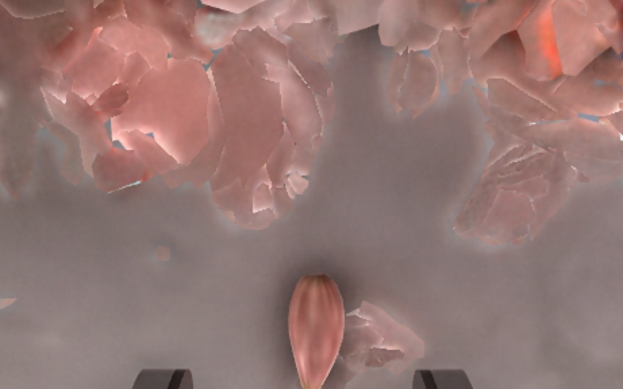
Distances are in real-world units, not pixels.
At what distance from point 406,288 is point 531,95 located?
0.155 ft

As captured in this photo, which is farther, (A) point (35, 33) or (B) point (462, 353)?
(B) point (462, 353)

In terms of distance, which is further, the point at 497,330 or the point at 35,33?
the point at 497,330

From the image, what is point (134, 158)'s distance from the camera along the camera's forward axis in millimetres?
109

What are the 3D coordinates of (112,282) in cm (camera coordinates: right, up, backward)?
(-4.3, -1.9, -11.9)

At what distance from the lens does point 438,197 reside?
0.11 metres

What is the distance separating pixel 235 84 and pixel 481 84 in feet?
0.15

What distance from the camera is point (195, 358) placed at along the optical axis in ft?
0.41

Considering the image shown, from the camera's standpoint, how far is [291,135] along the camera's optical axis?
0.353 feet

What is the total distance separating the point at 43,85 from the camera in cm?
10.5

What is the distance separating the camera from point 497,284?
120 millimetres

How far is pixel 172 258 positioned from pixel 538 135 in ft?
0.26

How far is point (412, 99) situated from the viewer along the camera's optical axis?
0.11m

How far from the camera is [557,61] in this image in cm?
10.2

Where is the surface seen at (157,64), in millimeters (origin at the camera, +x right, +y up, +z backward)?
(-29, 24, -104)

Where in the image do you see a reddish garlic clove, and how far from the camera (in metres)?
[314, 318], 0.111 metres

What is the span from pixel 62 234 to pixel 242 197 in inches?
1.55
